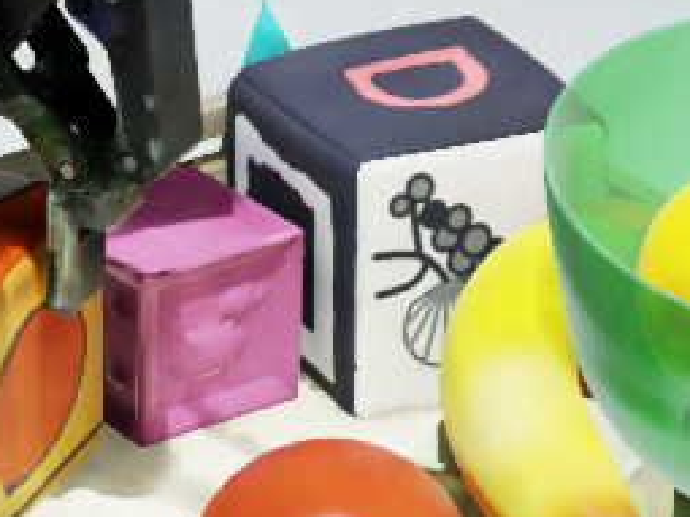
Q1. depth from camera for the yellow banana at [515, 380]
Don't use digits.
A1. one hundred forty-one centimetres

Q2. Give me the range from the camera to the point at [50, 355]. Don't use digits.
A2. one hundred fifty-one centimetres

Q3. Distance of the point at [198, 290] from the lens? Don't use digits.
A3. one hundred fifty-five centimetres

Q4. Say the depth of the point at [152, 50]. Don't use digits.
A4. one hundred forty-four centimetres

Q5. Say the depth of the point at [12, 25]. Don't use digits.
A5. one hundred forty-five centimetres

